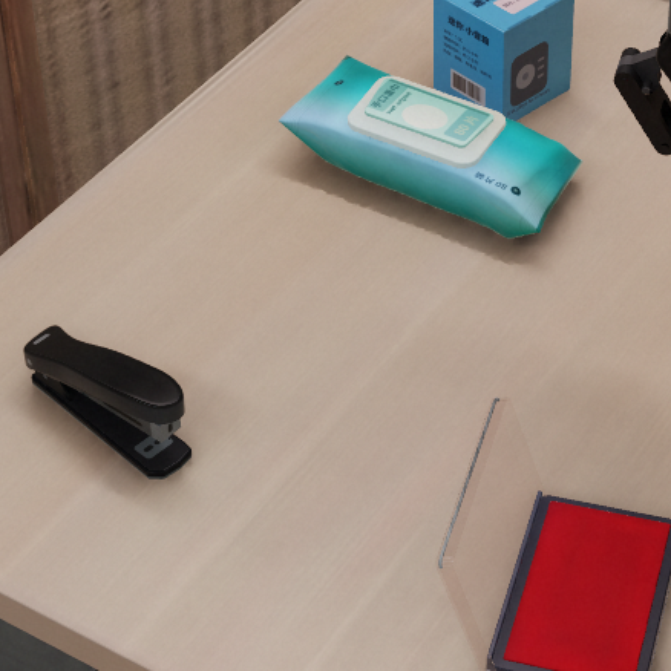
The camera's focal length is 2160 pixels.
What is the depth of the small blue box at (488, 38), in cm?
150.7
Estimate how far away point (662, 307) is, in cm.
136.0
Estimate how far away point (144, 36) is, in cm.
233.9
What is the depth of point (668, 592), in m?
1.173
